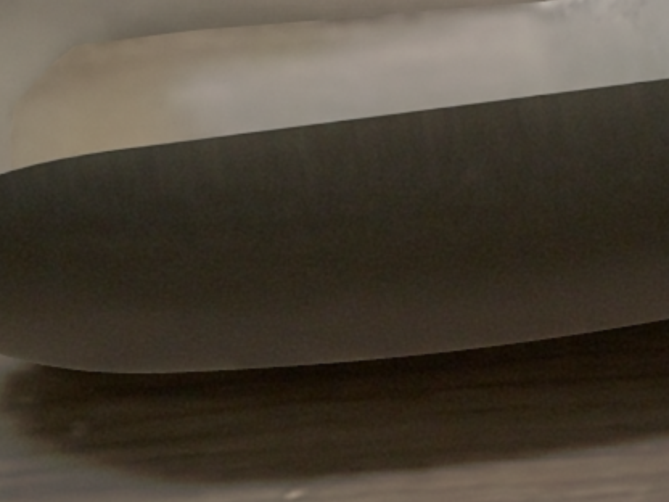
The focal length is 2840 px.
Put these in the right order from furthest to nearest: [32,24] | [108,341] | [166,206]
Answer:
[32,24] > [108,341] > [166,206]

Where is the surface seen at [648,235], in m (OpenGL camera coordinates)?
(0.039, 0.002, -0.356)

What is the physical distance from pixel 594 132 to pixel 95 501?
0.274 feet

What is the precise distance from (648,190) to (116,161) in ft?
0.215

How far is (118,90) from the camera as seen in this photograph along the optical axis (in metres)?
0.415

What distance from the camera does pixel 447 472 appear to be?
376mm

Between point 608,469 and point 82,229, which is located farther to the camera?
point 608,469

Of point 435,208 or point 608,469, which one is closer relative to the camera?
point 435,208

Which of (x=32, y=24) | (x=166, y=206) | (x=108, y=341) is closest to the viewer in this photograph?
(x=166, y=206)

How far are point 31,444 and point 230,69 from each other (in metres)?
0.066

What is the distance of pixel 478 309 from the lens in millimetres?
367

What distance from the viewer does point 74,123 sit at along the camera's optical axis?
1.358ft

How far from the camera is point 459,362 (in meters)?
0.396

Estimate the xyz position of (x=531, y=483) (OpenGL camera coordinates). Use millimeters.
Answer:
(26, -31, -373)

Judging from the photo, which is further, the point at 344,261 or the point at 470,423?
the point at 470,423

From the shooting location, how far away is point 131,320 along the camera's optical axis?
361 millimetres

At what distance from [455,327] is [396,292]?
0.70 inches

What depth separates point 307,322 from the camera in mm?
365

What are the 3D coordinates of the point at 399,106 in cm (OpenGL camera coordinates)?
(0.9, 2.1, -41.4)

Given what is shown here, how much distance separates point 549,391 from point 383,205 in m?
0.055

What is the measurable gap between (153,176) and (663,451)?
82 millimetres

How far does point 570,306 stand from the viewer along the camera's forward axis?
14.64 inches

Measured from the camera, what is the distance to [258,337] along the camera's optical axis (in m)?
0.369
